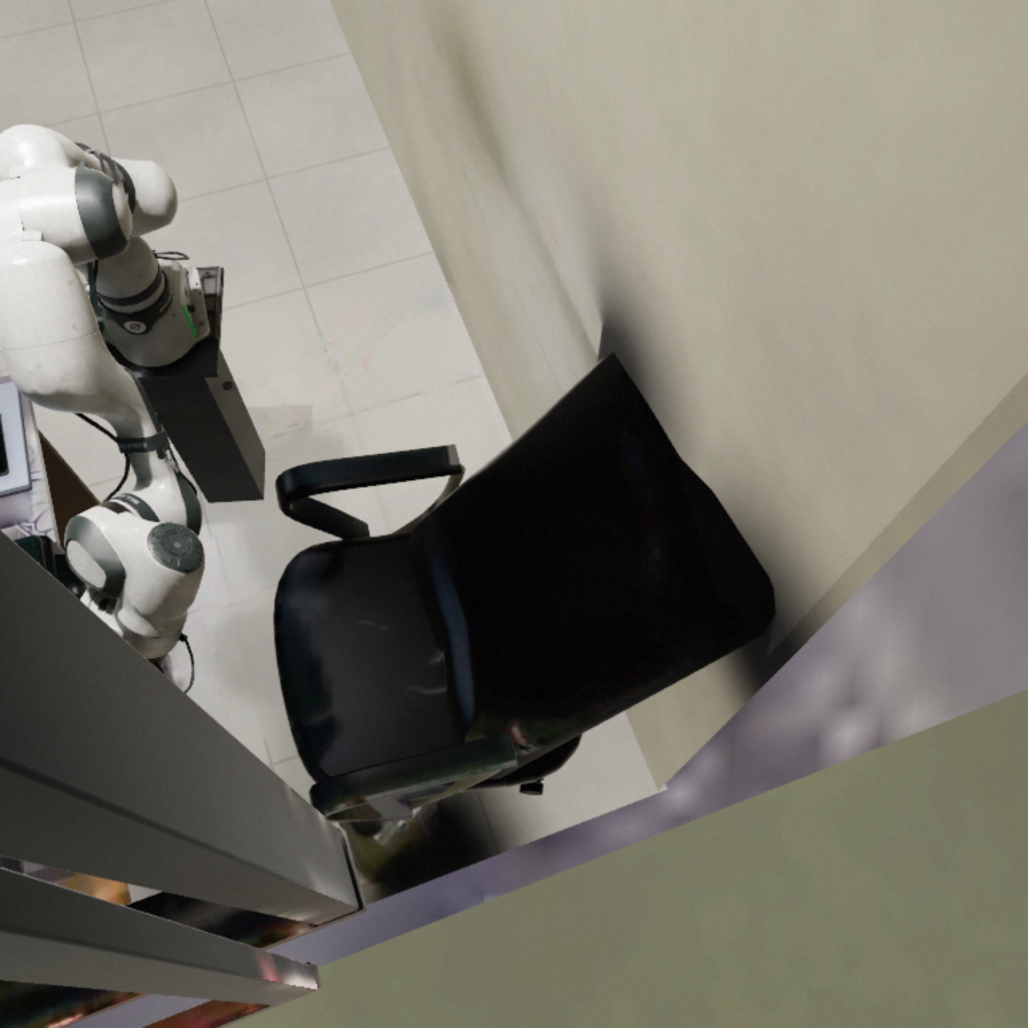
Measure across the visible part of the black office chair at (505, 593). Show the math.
Actual span ≈ 61.2 cm
Edge pixels: (452, 444), (566, 762)
Apparent span = √((566 − 452)² + (762 − 444)²) = 338 px
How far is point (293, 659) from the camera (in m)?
1.848
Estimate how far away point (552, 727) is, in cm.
156.6
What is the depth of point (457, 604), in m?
1.772
